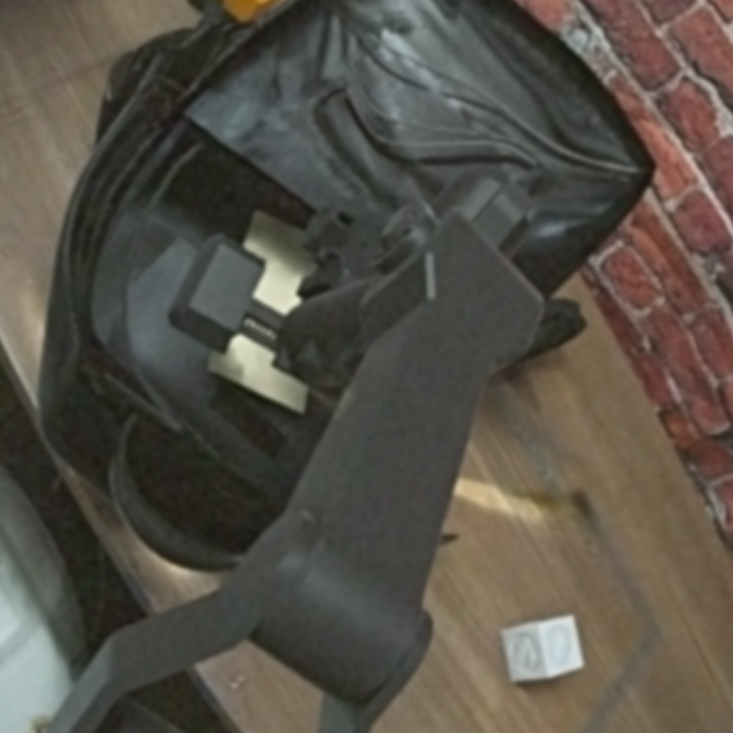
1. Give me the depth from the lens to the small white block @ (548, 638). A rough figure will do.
approx. 27 inches
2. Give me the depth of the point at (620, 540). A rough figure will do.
approx. 34 inches
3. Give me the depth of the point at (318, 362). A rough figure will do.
approx. 17 inches
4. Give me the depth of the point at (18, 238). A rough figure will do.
approx. 23 inches
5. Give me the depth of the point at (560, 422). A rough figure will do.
approx. 35 inches
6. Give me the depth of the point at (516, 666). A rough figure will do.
approx. 27 inches
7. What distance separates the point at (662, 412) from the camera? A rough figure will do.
approx. 40 inches
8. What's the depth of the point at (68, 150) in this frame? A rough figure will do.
approx. 25 inches
